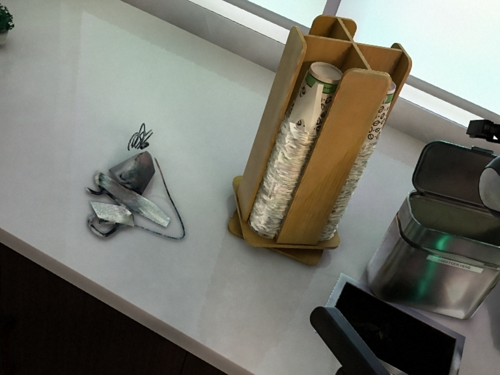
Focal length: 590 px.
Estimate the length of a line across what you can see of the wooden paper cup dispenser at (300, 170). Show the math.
Physical size ≈ 46.1 cm
Edges: (268, 249), (354, 41)
Size in pixels = √((354 − 268)² + (249 − 41)²) = 225 px
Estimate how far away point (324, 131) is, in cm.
106.9
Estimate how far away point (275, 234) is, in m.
1.252
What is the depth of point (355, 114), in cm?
105.5
